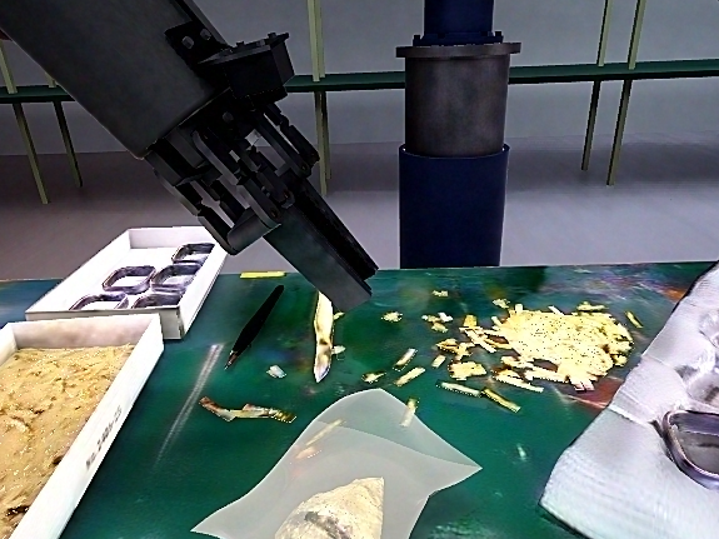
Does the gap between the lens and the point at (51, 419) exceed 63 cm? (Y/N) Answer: N
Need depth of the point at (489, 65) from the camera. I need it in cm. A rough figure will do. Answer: About 69 cm
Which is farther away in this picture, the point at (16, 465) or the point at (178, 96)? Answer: The point at (16, 465)
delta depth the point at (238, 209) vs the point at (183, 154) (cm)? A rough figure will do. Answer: About 4 cm
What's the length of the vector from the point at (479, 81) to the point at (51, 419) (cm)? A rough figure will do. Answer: About 64 cm
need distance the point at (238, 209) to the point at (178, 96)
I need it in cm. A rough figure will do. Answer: About 6 cm
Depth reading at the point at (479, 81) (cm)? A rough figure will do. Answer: About 70 cm
